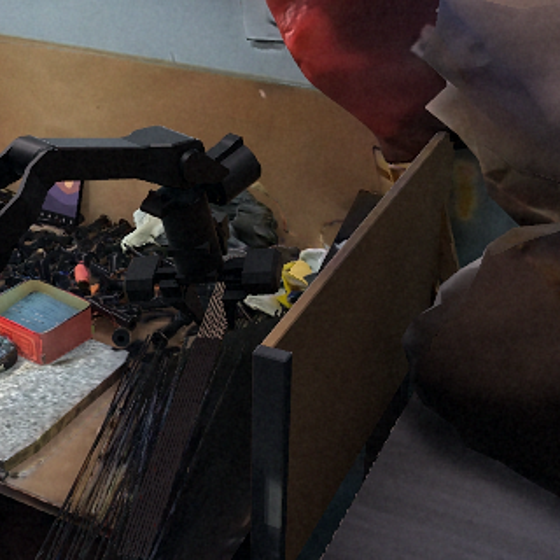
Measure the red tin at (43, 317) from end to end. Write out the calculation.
Actual size ~ 11.6 cm
Edge pixels: (8, 337), (82, 297)
Size in pixels = sqrt((82 - 8)**2 + (337 - 297)**2) = 84 px
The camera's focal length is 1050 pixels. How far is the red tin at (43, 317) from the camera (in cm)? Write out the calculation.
Distance = focal length * actual size / size in pixels = 1050 * 11.6 / 84 = 145.0 cm
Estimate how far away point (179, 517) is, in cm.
107.5
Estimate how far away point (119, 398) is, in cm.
130.4
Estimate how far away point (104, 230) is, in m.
1.697
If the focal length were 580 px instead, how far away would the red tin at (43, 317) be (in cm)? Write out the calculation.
Distance = focal length * actual size / size in pixels = 580 * 11.6 / 84 = 80.1 cm
